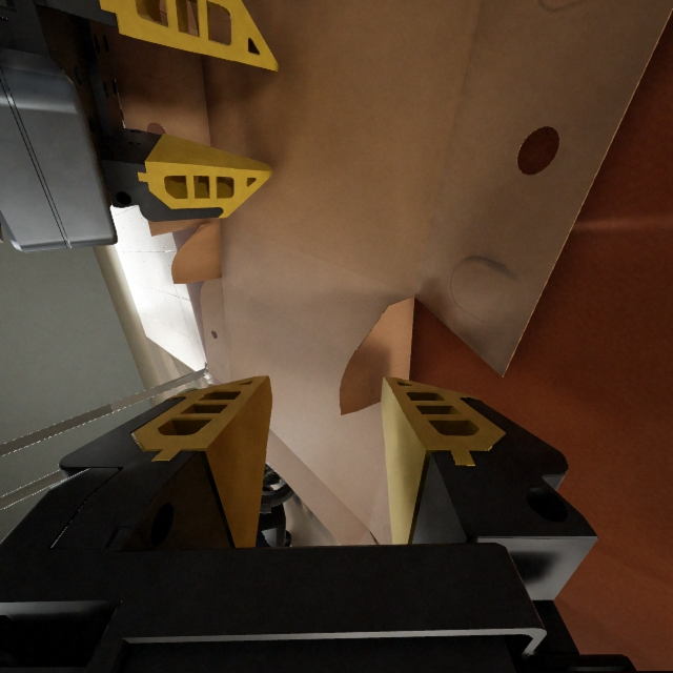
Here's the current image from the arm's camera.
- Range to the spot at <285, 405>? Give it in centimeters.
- 24.5 cm
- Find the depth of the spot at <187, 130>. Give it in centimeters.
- 19.5 cm
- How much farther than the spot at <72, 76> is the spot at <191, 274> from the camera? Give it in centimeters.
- 12.7 cm
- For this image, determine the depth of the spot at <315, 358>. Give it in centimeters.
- 19.6 cm
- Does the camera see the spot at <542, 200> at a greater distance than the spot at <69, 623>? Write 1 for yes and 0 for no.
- 1
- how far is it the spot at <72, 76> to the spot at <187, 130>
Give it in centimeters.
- 9.2 cm
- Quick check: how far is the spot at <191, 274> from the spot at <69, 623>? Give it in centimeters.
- 22.8 cm
